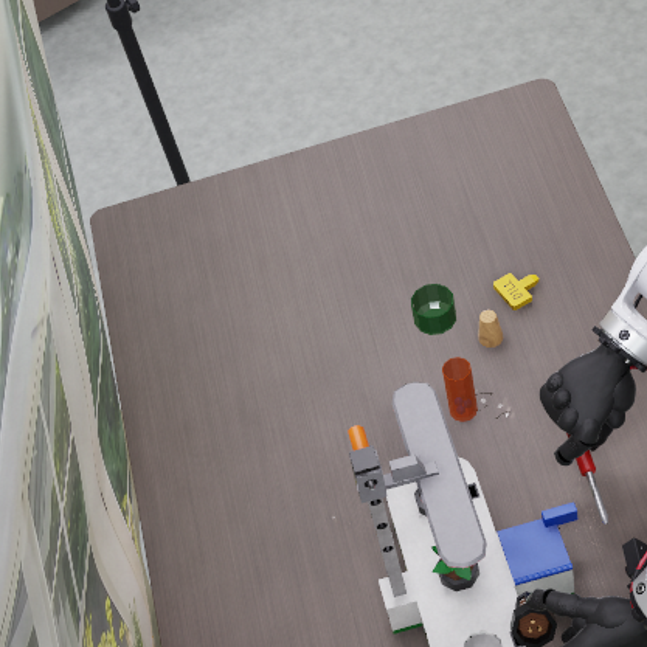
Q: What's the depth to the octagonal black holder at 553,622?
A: About 1.70 m.
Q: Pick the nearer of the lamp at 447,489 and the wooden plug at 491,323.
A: The lamp.
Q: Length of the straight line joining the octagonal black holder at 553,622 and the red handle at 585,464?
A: About 0.24 m.
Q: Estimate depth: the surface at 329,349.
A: About 2.15 m.
